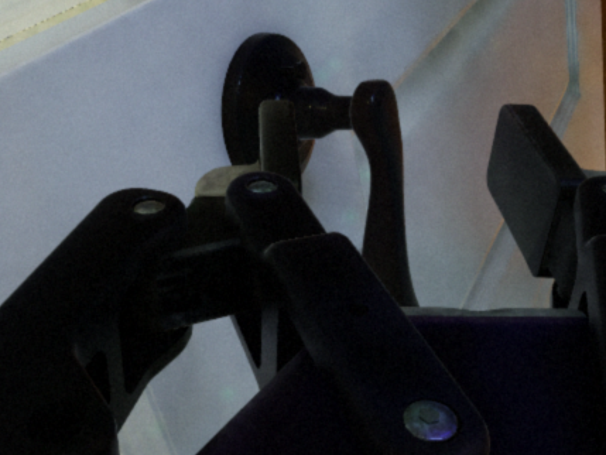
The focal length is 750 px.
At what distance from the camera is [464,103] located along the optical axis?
0.54 m

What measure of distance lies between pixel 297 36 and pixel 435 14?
7.03 inches

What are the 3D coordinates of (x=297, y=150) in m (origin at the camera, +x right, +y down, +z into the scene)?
(-0.001, -0.015, 0.142)

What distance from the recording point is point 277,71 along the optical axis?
11.43 inches

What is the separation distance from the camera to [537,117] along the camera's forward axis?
156 mm

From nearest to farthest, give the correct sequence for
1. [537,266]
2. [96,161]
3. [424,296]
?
[537,266]
[96,161]
[424,296]

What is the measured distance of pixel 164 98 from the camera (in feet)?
0.82

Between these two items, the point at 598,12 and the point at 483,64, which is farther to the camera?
the point at 598,12

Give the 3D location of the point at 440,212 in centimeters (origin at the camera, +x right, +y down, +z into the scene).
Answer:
(9.3, -1.0, 51.2)

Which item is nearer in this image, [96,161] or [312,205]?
[96,161]

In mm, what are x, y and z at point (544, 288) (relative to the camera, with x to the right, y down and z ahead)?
(269, 68, 843)

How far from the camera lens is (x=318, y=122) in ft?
0.94

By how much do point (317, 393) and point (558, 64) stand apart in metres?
0.81

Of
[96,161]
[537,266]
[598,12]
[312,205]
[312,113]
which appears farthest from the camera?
[598,12]

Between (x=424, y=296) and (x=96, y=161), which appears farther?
(x=424, y=296)

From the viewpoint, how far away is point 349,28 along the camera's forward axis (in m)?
0.37

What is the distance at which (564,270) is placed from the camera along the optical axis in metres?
0.14

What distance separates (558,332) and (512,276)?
60.5 cm

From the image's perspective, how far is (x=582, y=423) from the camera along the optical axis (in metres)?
0.09

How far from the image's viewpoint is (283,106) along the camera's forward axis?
15.7 cm

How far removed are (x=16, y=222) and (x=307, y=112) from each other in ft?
0.41

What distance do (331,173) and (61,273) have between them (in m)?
0.26

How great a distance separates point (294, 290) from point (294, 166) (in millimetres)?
46
